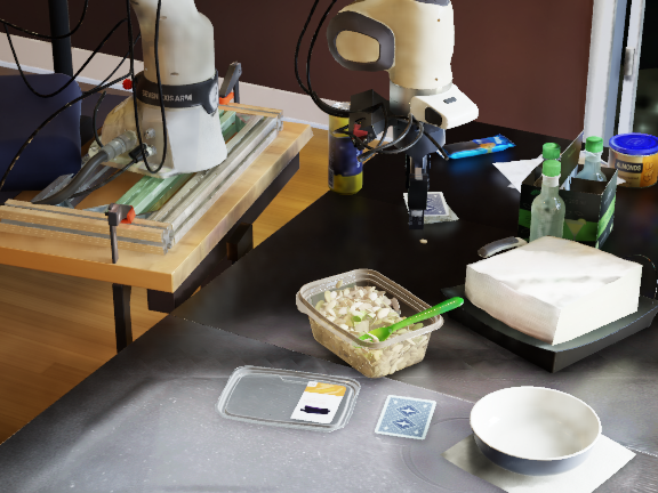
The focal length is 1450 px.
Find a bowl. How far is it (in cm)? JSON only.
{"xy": [529, 444], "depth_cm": 175.1}
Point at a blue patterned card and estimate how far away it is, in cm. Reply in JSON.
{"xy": [401, 410], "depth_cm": 183.1}
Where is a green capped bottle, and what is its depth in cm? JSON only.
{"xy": [548, 223], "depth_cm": 213.0}
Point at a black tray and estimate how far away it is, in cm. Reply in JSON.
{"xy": [608, 334], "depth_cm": 194.1}
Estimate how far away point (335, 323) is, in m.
1.948
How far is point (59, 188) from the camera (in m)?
2.243
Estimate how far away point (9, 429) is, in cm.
311.3
